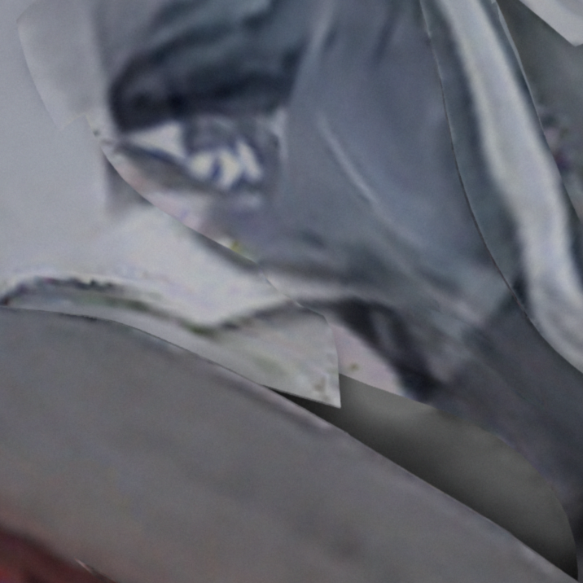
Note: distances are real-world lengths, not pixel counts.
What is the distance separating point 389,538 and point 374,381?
0.222ft

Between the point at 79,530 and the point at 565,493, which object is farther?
the point at 565,493

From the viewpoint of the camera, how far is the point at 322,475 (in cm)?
69.3

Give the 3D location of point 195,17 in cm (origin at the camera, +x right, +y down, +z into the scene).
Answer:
(-2.2, -6.4, 75.1)

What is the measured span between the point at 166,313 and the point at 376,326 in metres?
0.05

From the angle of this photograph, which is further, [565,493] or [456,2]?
[565,493]

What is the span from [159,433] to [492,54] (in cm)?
10.9

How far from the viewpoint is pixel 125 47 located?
0.75 metres

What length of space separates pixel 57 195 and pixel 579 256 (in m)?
0.13

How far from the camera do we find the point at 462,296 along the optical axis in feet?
2.27

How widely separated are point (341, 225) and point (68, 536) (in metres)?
0.10

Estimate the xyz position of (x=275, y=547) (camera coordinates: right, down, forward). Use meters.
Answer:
(-0.003, 0.055, 0.683)

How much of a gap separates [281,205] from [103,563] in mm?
105

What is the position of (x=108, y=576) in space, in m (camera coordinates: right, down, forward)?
(-0.039, 0.061, 0.681)

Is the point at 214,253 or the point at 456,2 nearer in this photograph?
the point at 456,2

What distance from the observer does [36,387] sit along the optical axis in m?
0.69

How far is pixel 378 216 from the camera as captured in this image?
69.8 cm

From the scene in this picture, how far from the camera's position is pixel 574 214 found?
0.69 m

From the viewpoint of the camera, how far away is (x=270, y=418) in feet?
2.29

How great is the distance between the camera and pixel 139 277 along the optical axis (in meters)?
0.73

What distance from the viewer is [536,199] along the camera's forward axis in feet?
2.25
